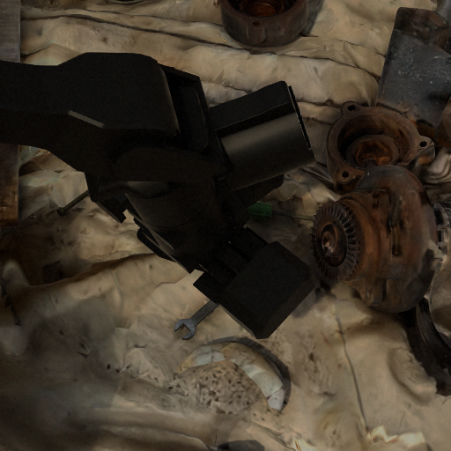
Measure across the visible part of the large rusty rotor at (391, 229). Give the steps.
Actual size ≈ 10.1 cm
Edge pixels: (350, 287), (423, 185)
Size in pixels = √((423 − 350)² + (287 − 185)²) = 125 px
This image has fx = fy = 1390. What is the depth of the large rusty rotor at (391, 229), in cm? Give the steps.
Distance from the camera = focal length × actual size / size in pixels = 1390 × 10.1 / 125 = 112.3 cm
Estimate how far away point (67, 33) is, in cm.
125.2
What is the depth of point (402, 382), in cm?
108.6
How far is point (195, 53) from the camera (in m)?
1.252
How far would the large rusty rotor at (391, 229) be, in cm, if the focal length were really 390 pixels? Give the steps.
Distance from the camera = focal length × actual size / size in pixels = 390 × 10.1 / 125 = 31.5 cm
